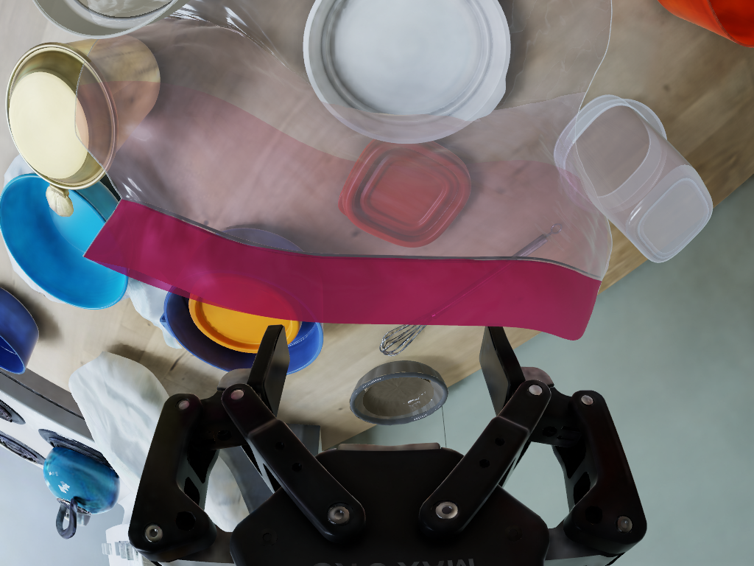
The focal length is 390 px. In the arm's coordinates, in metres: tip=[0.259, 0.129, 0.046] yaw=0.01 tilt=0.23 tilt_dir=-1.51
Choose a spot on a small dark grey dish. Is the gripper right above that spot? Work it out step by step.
Small dark grey dish: pixel (416, 399)
Where the gripper would land: (380, 224)
Gap right in the image ≈ 0.037 m
Gap up in the image ≈ -0.207 m
Image right, in the arm's axes = (cos(yaw), sin(yaw)) = (cos(0.01), sin(0.01)) = (1.000, 0.010)
Image up, in the arm's axes = (-sin(yaw), cos(yaw)) = (-0.010, 1.000)
Move = gap right × image right + gap up × image up = 0.037 × (1.000, 0.010) + (-0.207) × (-0.010, 1.000) = (0.039, -0.207) m
New position = tip + move = (0.259, 0.129) + (0.039, -0.207) = (0.298, -0.078) m
Length of the move = √(0.039² + (-0.207)²) = 0.211 m
Lined up (within 0.02 m)? 0.211 ≥ 0.02, so no
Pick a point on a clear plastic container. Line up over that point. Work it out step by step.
Clear plastic container: pixel (601, 137)
Where the gripper would land: (380, 224)
Gap right in the image ≈ 0.114 m
Gap up in the image ≈ 0.074 m
Image right, in the arm's axes = (cos(yaw), sin(yaw)) = (cos(0.01), sin(0.01)) = (1.000, 0.010)
Image up, in the arm's axes = (-sin(yaw), cos(yaw)) = (-0.010, 1.000)
Move = gap right × image right + gap up × image up = 0.114 × (1.000, 0.010) + 0.074 × (-0.010, 1.000) = (0.113, 0.075) m
New position = tip + move = (0.259, 0.129) + (0.113, 0.075) = (0.372, 0.204) m
Length of the move = √(0.113² + 0.075²) = 0.136 m
Lined up before the move (within 0.02 m)? 0.136 ≥ 0.02, so no
